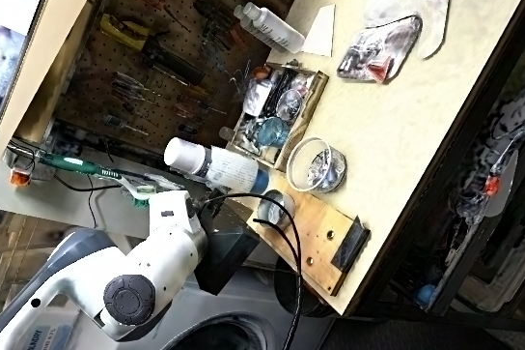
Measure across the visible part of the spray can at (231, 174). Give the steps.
Physical size ≈ 8.0 cm
Edges: (227, 187), (239, 154)
Size in the image = √((239 − 227)² + (187 − 154)²) = 35 px
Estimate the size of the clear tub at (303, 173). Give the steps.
Physical size ≈ 12.2 cm
Edges: (292, 149), (337, 187)
Size in the image = √((337 − 292)² + (187 − 149)²) = 59 px
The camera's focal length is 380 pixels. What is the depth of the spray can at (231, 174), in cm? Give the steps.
Depth = focal length × physical size / size in the image = 380 × 8.0 / 35 = 86.9 cm
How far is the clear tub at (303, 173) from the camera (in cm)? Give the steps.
Depth = focal length × physical size / size in the image = 380 × 12.2 / 59 = 78.6 cm
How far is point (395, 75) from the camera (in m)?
0.737
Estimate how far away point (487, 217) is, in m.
0.700
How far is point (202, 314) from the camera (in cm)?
130.2
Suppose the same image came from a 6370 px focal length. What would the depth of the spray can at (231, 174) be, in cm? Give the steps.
Depth = focal length × physical size / size in the image = 6370 × 8.0 / 35 = 1456.0 cm
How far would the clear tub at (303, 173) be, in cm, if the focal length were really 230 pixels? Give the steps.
Depth = focal length × physical size / size in the image = 230 × 12.2 / 59 = 47.6 cm
